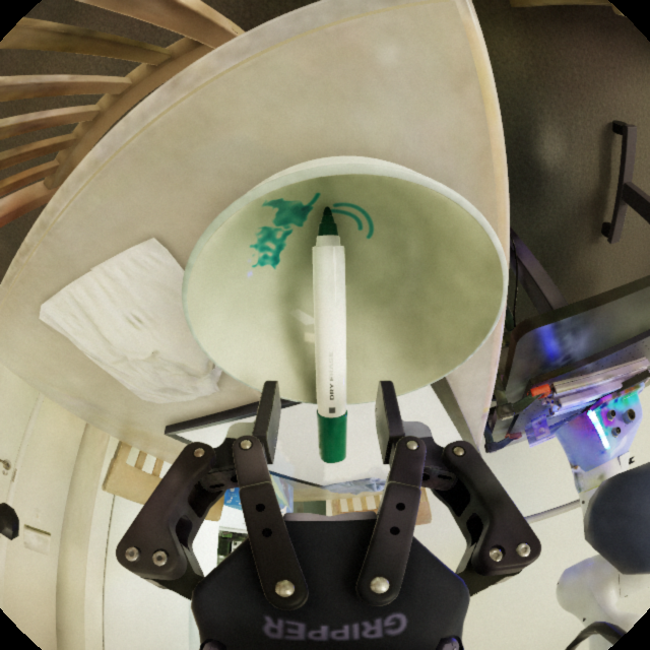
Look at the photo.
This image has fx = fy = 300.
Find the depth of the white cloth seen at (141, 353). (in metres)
0.256m.

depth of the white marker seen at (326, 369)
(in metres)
0.164m.

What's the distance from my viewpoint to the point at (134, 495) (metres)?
0.596m.

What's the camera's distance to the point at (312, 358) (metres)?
0.201m.

